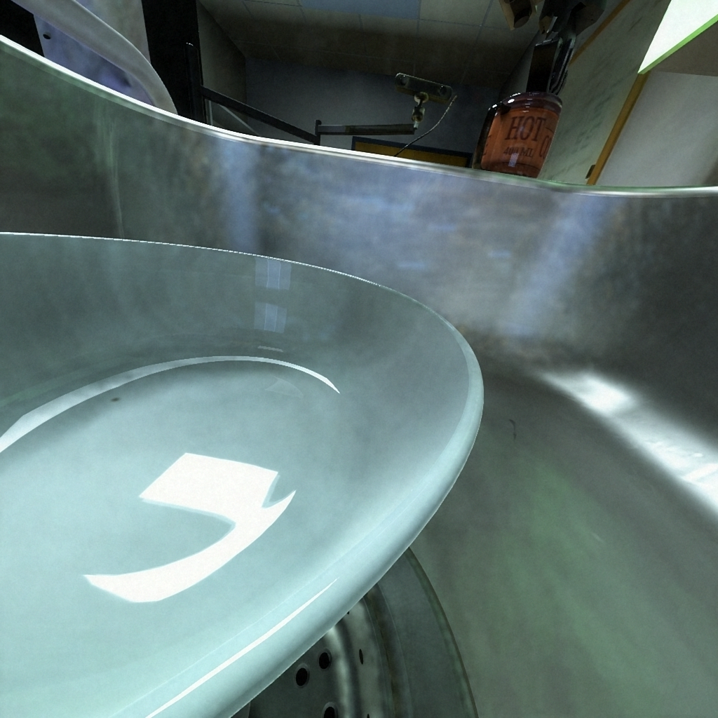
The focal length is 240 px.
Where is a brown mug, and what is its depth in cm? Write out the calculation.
Pixel: (510, 123)
Edge pixels: (483, 122), (551, 142)
Size in the image = √((551 − 483)² + (142 − 122)²) = 71 px
True size ≈ 10.2 cm
Depth = focal length × true size ÷ size in the image = 240 × 10.2 ÷ 71 = 34.5 cm
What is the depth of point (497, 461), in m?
0.12
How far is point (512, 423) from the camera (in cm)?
15.1
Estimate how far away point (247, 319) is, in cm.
15.9
